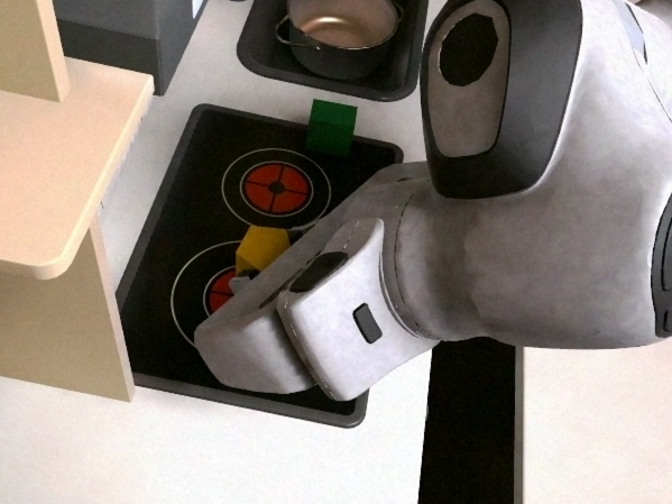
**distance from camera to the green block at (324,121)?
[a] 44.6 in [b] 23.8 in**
[b] 23.8 in

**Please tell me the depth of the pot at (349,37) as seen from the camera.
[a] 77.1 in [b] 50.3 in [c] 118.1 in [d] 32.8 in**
[d] 32.8 in

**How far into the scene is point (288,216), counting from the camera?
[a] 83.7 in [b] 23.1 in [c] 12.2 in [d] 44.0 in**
[b] 23.1 in

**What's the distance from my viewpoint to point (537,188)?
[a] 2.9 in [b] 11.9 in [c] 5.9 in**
[b] 11.9 in

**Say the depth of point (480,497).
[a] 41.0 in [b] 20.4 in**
[a] 41.0 in

